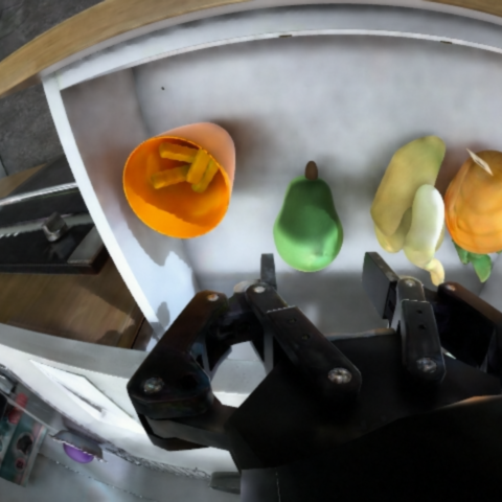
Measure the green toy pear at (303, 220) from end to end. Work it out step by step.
Physical span ~ 7.4 cm
Endpoints: (291, 180), (319, 269)
Apparent span = sqrt((319 - 291)**2 + (269 - 180)**2) = 93 px
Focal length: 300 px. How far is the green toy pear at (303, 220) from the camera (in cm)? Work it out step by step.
Depth = focal length * physical span / apparent span = 300 * 7.4 / 93 = 23.9 cm
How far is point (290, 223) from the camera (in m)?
0.224
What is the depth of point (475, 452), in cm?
2.9
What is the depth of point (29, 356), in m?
0.224
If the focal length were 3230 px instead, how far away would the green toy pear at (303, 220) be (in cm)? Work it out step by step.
Depth = focal length * physical span / apparent span = 3230 * 7.4 / 93 = 257.0 cm
